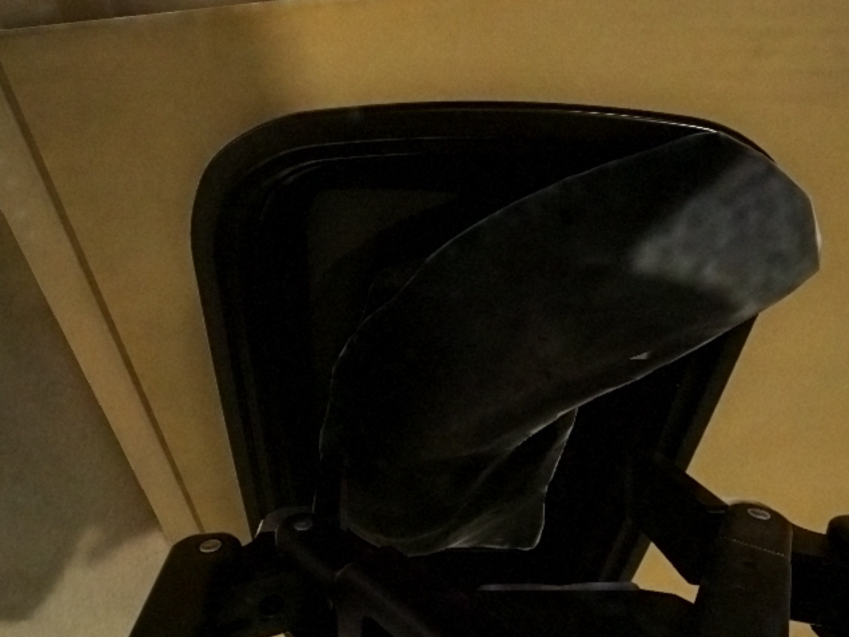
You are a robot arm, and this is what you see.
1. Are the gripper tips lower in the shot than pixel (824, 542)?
No.
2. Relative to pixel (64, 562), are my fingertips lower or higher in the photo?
In the photo, the fingertips appear higher than pixel (64, 562).
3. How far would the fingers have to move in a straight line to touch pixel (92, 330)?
Around 15.0 cm, I'd say.
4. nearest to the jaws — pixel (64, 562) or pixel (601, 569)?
Pixel (601, 569) is the closer one.
